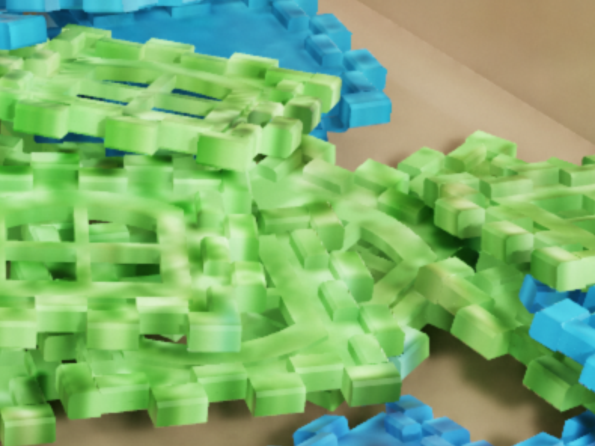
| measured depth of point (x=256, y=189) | 20.4 inches |
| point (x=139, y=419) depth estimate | 18.6 inches |
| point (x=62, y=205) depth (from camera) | 19.3 inches |
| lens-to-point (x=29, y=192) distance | 19.5 inches |
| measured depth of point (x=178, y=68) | 20.8 inches |
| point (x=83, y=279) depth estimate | 18.5 inches |
